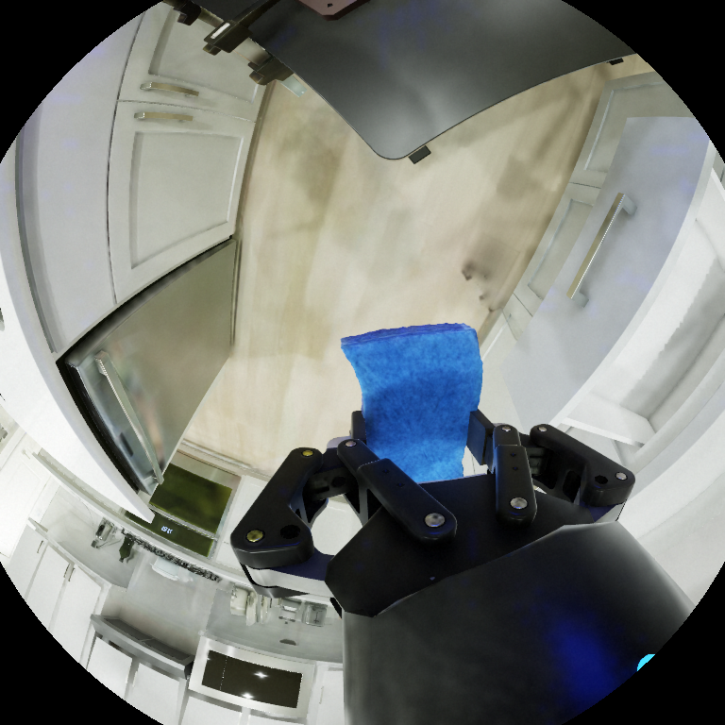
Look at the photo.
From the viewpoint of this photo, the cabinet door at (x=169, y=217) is 53.0 centimeters away.
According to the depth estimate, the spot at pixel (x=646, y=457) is 31.5 centimeters from the camera.
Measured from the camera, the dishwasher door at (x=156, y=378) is 66.5 centimeters away.
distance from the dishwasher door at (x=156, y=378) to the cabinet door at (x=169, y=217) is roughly 44.0 centimeters
